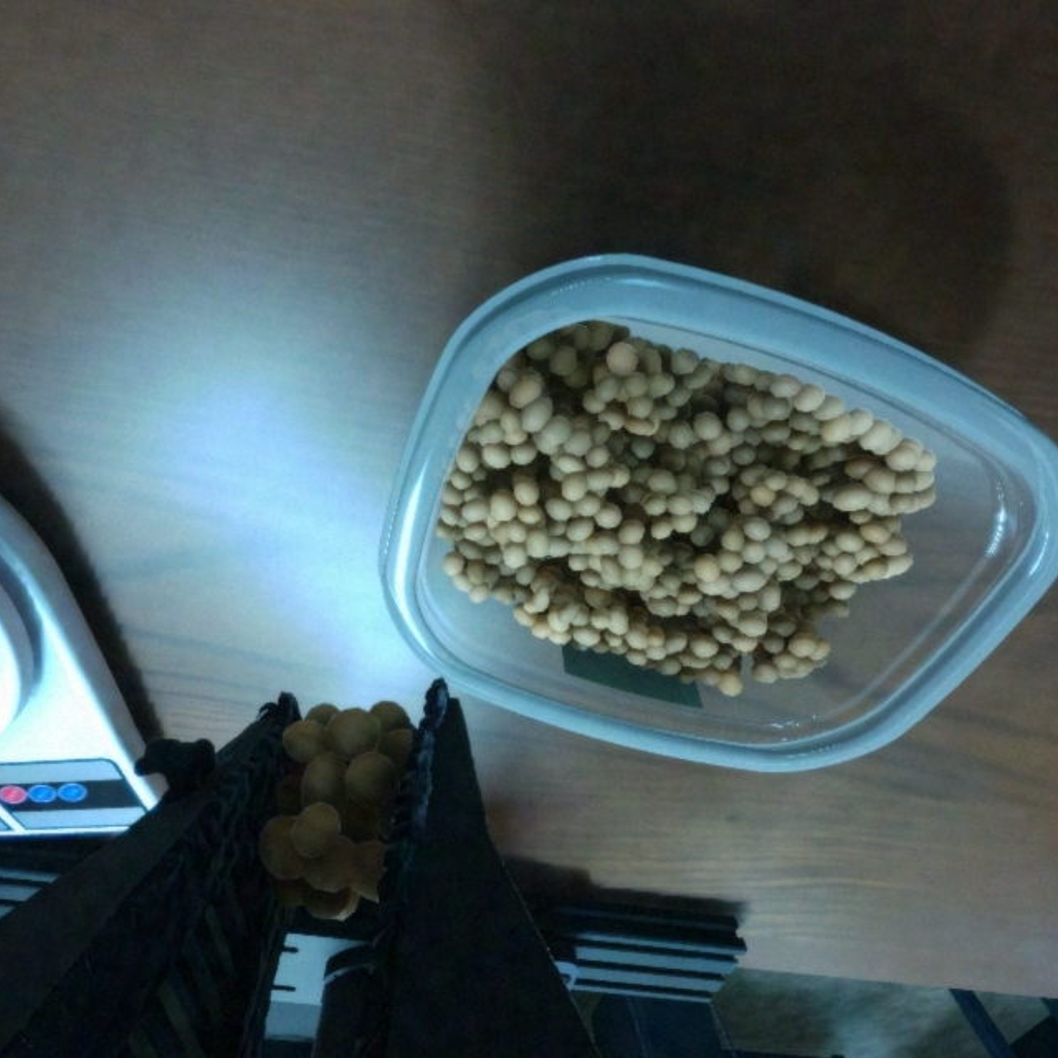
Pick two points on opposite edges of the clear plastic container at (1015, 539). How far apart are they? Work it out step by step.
True span ≈ 12.3 cm
Opposite edges: (653, 752), (803, 301)
Apparent span = √((803 - 653)² + (752 - 301)²) = 475 px
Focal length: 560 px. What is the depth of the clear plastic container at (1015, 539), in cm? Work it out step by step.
Depth = focal length × true span / apparent span = 560 × 12.3 / 475 = 14.5 cm
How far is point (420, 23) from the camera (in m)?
0.149
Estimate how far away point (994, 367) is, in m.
0.190
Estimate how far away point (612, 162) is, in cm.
16.3
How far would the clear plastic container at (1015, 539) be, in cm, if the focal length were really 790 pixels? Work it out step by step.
Depth = focal length × true span / apparent span = 790 × 12.3 / 475 = 20.5 cm
